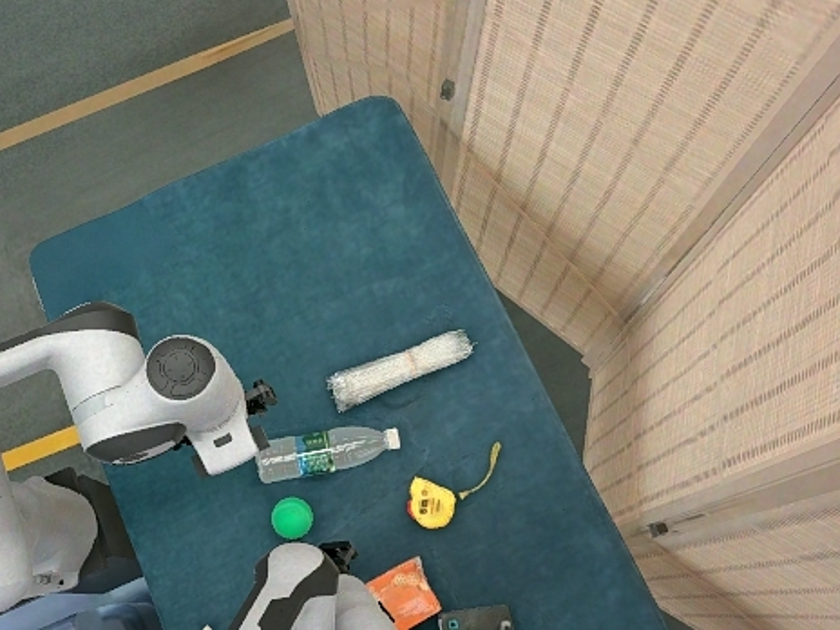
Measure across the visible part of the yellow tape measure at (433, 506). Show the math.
Actual size ≈ 6.6 cm
Endpoints: (412, 497), (452, 515)
Size in pixels = √((452 - 412)² + (515 - 497)²) = 44 px
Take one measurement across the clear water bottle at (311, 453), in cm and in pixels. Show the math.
Actual size ≈ 20.8 cm
Endpoints: (257, 463), (389, 440)
Size in pixels = √((389 - 257)² + (463 - 440)²) = 134 px
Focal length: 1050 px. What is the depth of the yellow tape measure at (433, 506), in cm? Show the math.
Depth = focal length · actual size / size in pixels = 1050 · 6.6 / 44 = 157.5 cm
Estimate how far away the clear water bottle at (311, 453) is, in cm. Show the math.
Depth = focal length · actual size / size in pixels = 1050 · 20.8 / 134 = 163.0 cm
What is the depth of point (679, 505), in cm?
143.6
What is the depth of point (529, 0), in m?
1.40
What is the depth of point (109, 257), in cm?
180.1
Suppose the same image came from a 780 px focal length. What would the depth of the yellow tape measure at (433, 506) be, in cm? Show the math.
Depth = focal length · actual size / size in pixels = 780 · 6.6 / 44 = 117.0 cm
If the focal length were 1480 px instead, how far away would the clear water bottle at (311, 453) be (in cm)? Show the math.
Depth = focal length · actual size / size in pixels = 1480 · 20.8 / 134 = 229.7 cm
